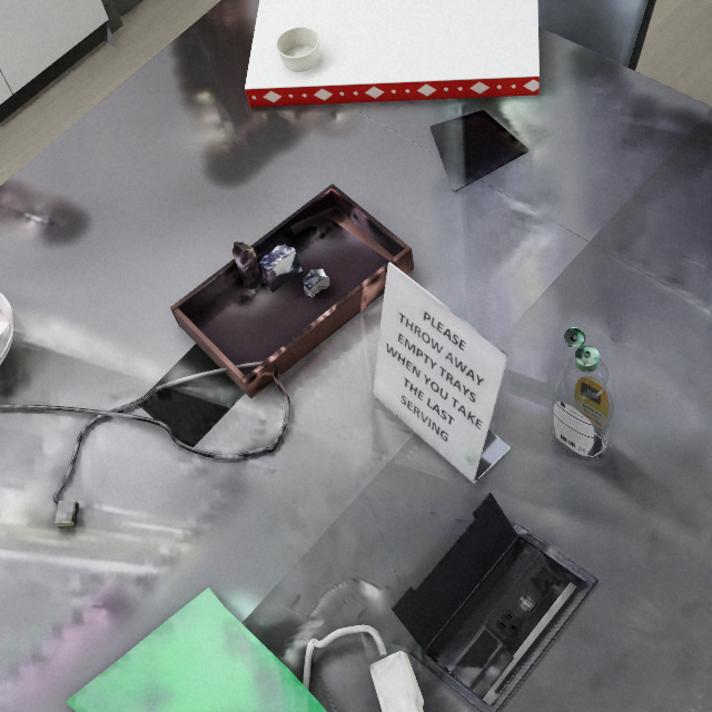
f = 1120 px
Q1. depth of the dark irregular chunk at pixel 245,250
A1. Close to 1.69 metres.

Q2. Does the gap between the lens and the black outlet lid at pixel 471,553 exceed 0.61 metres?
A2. Yes

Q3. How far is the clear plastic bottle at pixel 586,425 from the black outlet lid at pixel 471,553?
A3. Roughly 0.22 metres.

